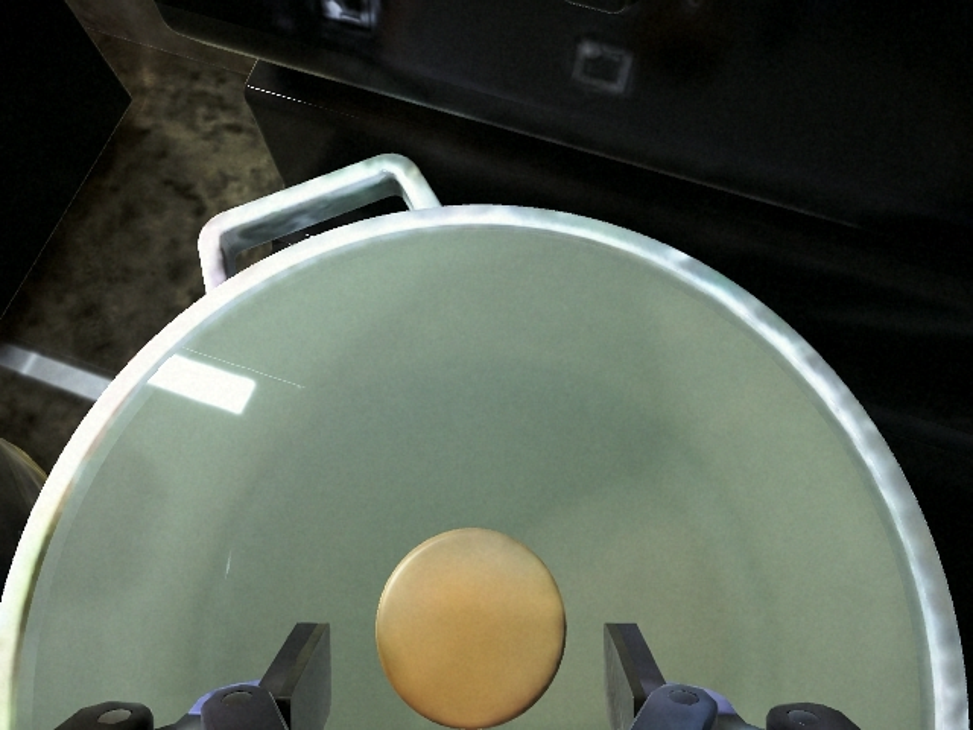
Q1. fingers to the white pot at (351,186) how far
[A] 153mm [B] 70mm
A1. [A]

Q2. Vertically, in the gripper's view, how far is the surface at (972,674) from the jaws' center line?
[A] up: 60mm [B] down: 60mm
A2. [B]

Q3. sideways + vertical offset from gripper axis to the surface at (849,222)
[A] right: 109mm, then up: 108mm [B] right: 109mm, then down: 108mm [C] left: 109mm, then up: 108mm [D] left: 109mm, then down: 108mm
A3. [A]

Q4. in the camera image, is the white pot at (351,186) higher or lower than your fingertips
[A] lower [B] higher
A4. [B]

